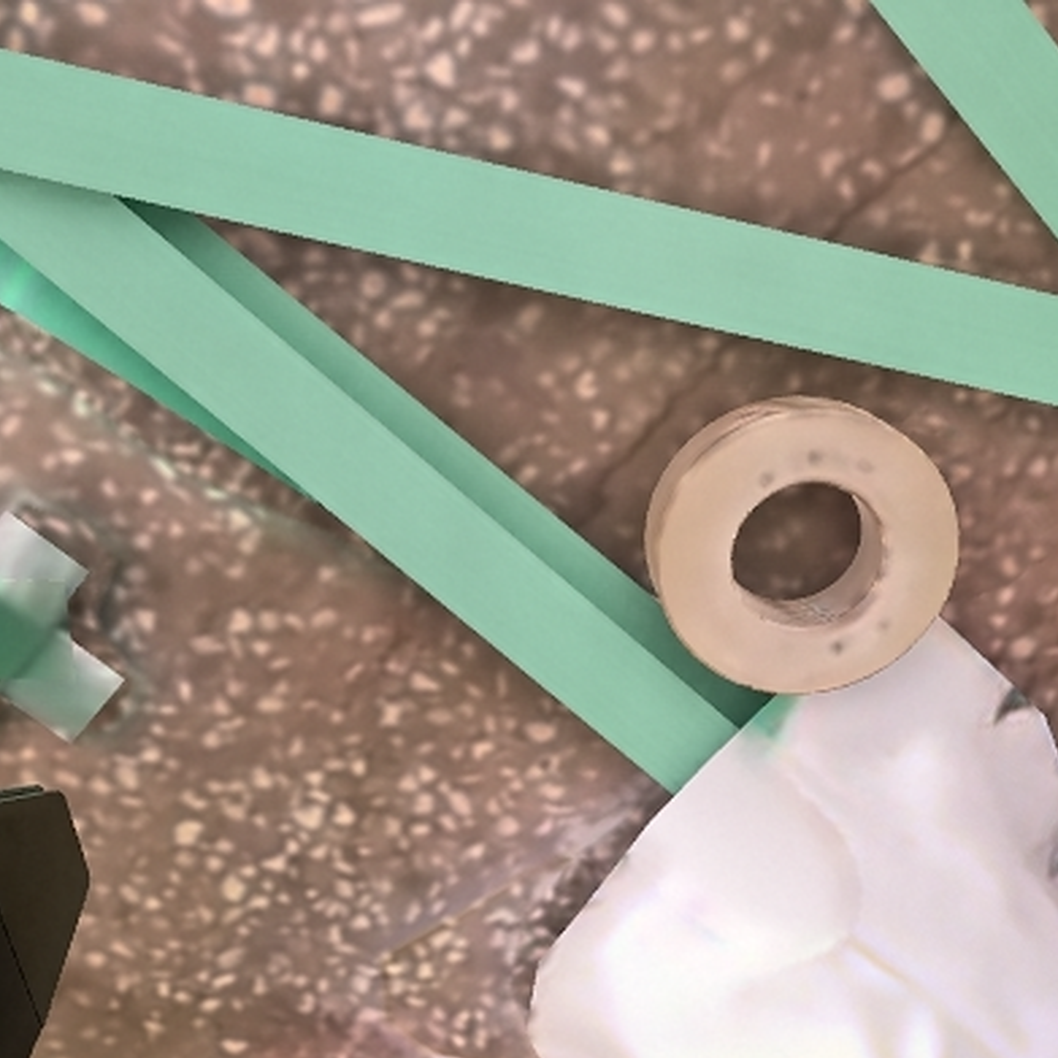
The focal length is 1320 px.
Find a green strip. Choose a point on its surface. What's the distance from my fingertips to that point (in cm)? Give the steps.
Where the fingertips would meet: pixel (583, 769), depth ≈ 11.0 cm
Green strip: pixel (358, 493), depth ≈ 19.7 cm
Ahead = object depth − fingertip depth = 19.7 − 11.0 = 8.7 cm
Right of the fingertips ≈ -3.2 cm
Down from the fingertips ≈ -2.6 cm
Straight-line distance = √(ahead² + right² + down²) = √(8.7² + (-3.2)² + (-2.6)²) = 9.6 cm
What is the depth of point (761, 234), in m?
0.187
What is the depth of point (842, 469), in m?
0.193
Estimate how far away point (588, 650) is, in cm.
20.6
